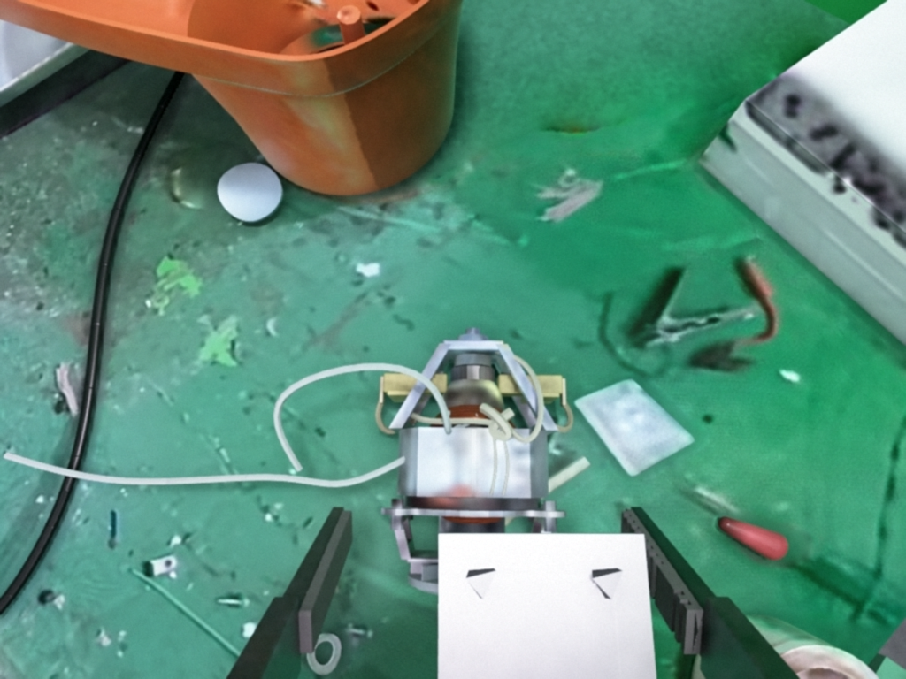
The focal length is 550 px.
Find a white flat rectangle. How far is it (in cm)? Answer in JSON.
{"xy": [619, 430], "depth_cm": 30.1}
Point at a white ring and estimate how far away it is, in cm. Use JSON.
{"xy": [324, 670], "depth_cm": 27.4}
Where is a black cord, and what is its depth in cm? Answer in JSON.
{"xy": [169, 90], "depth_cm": 35.5}
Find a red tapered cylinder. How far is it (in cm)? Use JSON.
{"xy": [750, 532], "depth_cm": 28.1}
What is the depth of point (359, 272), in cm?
32.9
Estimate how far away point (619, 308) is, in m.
0.32
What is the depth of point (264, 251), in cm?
33.3
